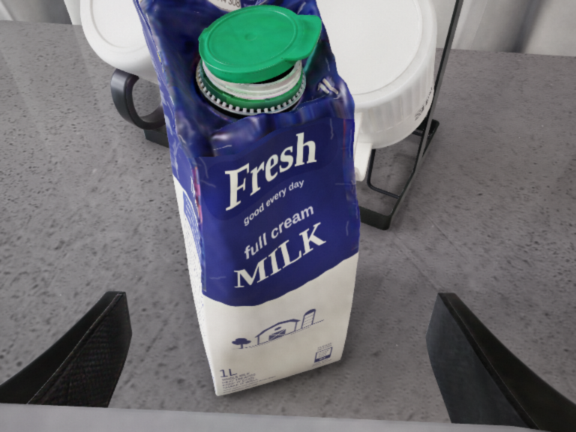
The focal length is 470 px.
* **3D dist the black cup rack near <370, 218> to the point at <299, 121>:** 21 centimetres.
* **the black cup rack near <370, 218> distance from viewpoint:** 34 centimetres.
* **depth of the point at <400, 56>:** 22 centimetres.
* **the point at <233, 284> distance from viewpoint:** 16 centimetres.
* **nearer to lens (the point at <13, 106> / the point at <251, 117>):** The point at <251, 117>.
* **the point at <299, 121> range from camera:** 14 centimetres.
